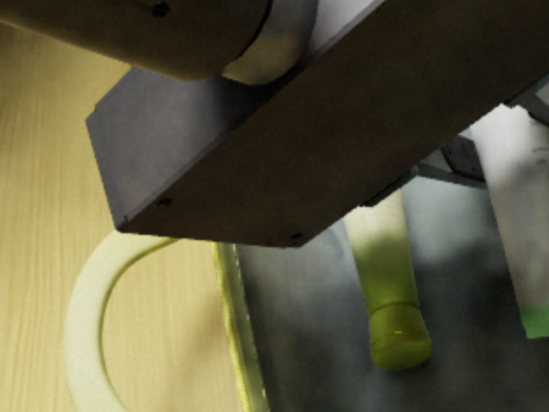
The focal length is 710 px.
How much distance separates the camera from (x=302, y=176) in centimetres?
23.3

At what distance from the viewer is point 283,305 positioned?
0.32 meters

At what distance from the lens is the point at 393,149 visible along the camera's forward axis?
0.24 metres

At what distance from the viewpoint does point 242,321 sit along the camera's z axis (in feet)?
0.91

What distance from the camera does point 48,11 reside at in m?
0.14

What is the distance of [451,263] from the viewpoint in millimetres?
325

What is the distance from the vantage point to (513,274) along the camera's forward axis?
0.854 ft

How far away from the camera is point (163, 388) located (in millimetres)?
356

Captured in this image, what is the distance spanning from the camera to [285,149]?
0.21 m

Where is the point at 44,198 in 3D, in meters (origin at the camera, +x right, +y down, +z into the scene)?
(-0.131, -0.004, 0.453)
